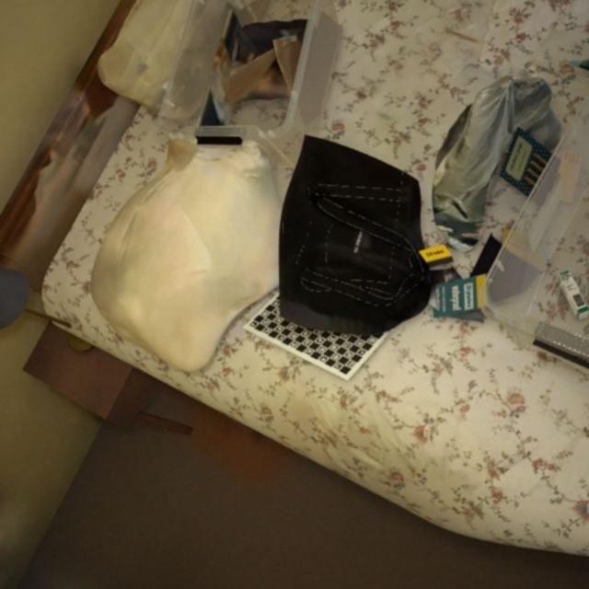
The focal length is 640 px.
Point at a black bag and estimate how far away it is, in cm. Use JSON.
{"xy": [360, 213], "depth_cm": 155.6}
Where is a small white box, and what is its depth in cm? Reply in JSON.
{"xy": [565, 284], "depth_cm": 141.1}
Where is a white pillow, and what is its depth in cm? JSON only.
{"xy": [187, 300], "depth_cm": 155.3}
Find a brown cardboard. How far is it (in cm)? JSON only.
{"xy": [239, 78], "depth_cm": 162.3}
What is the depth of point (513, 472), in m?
1.358
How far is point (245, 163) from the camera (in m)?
1.595
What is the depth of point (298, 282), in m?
1.481
